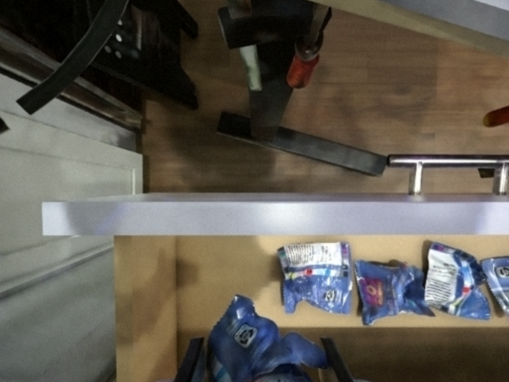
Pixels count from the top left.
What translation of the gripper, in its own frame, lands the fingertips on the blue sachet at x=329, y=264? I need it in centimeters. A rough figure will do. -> 7 to the right / 1 up / 12 forward
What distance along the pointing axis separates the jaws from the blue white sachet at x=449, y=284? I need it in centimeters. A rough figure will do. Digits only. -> 11
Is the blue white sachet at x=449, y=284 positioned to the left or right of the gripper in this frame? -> right
